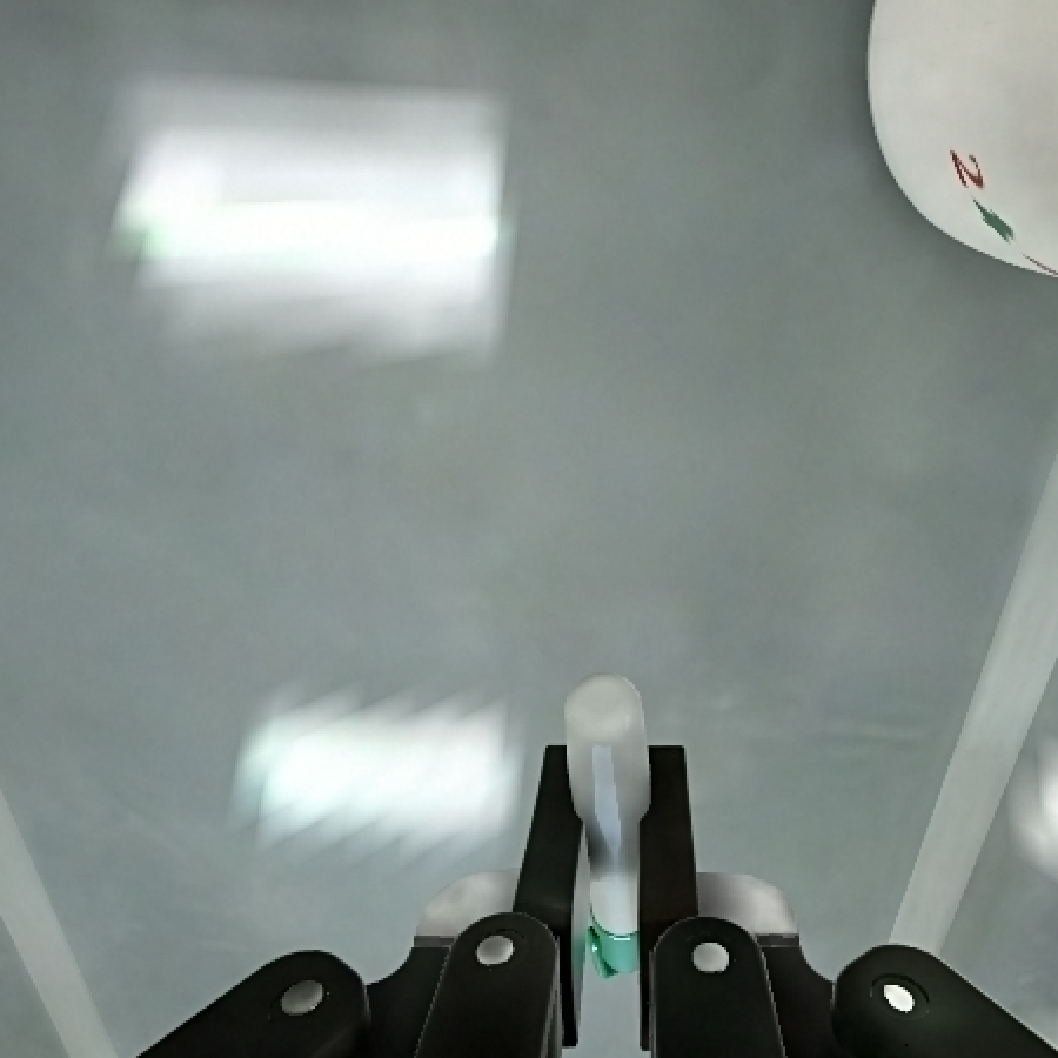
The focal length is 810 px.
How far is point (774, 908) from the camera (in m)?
0.098
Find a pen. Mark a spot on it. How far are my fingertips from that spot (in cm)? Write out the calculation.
Where the fingertips would meet: pixel (616, 800), depth ≈ 13.3 cm
Pen: pixel (598, 718), depth ≈ 8.9 cm
Forward = object depth - fingertip depth = 8.9 - 13.3 = -4.4 cm
Right of the fingertips ≈ -0.1 cm
Down from the fingertips ≈ -2.3 cm
Distance = √(forward² + right² + down²) = √((-4.4)² + (-0.1)² + (-2.3)²) = 5.0 cm
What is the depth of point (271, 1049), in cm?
7.5
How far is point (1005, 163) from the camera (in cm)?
13.6
